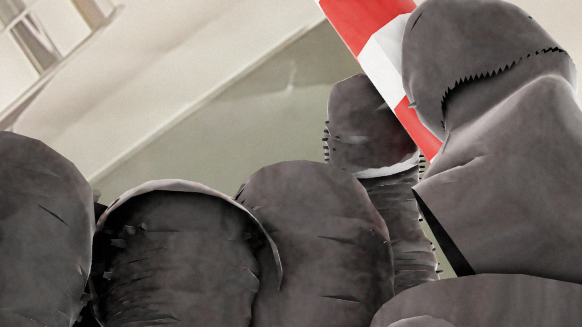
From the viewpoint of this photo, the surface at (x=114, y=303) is 62 mm away.
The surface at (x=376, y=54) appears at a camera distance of 110 mm.
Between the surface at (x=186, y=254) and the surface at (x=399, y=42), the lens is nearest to the surface at (x=186, y=254).
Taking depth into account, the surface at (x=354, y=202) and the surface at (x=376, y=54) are 44 mm apart.
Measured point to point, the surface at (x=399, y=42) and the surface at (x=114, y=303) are 69 mm apart.
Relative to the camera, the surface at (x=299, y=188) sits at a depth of 74 mm.
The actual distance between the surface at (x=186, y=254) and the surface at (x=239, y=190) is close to 19 mm.
